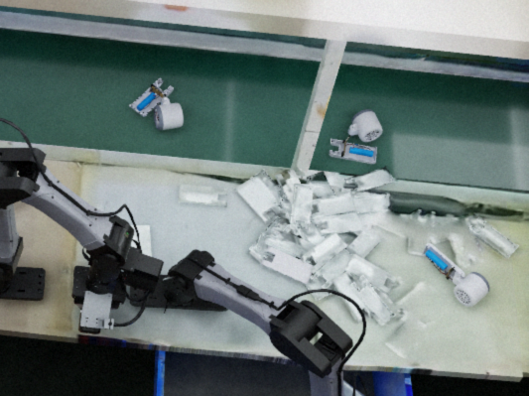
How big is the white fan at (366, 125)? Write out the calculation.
Real size: about 7.0 cm
Edge pixels: (349, 134), (377, 120)
Apparent size = sqrt((377 - 349)^2 + (134 - 120)^2) = 31 px
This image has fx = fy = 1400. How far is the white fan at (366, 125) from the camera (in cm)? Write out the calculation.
Depth = focal length * real size / apparent size = 1400 * 7.0 / 31 = 316.1 cm
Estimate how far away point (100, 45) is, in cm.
316.7
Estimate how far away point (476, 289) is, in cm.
284.9
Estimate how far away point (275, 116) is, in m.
3.12
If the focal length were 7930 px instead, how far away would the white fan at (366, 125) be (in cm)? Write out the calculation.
Depth = focal length * real size / apparent size = 7930 * 7.0 / 31 = 1790.6 cm
